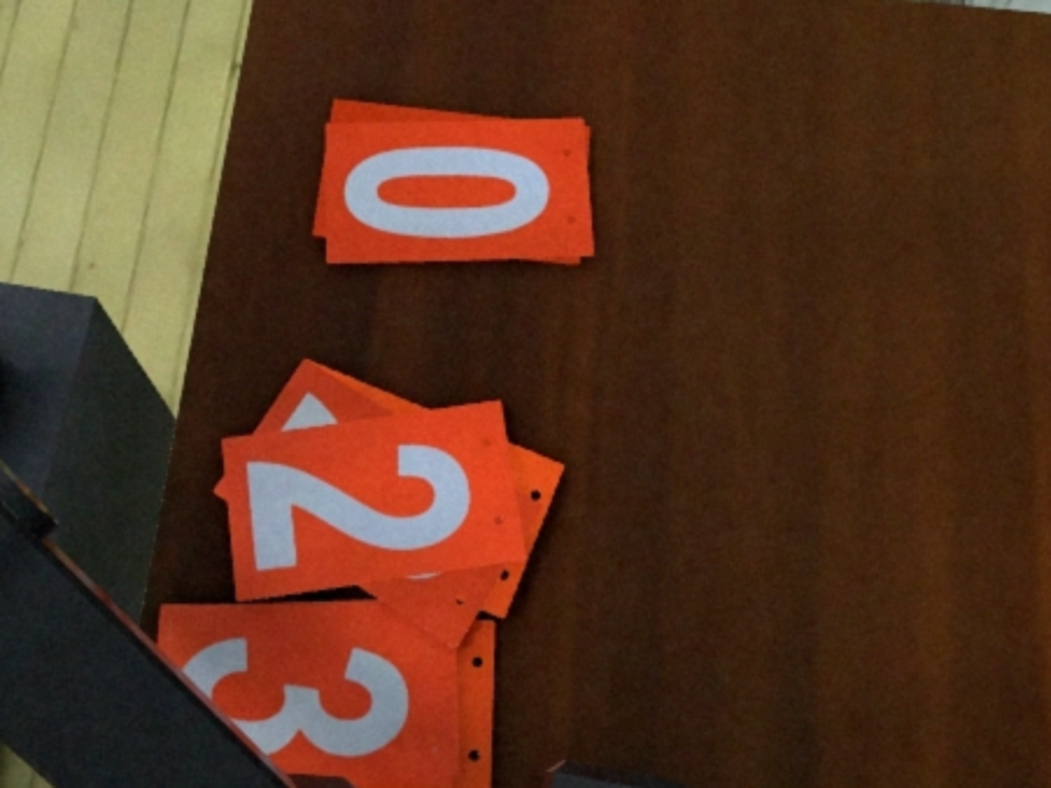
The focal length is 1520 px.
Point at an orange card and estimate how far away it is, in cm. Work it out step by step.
Pixel: (332, 500)
Edges: (228, 520), (512, 479)
Apparent size = sqrt((512 - 228)^2 + (520 - 479)^2) = 287 px
Real size ≈ 13.8 cm
Distance = focal length * real size / apparent size = 1520 * 13.8 / 287 = 73.1 cm
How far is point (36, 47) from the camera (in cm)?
169.6
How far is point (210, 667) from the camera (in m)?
0.707
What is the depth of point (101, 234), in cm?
160.8
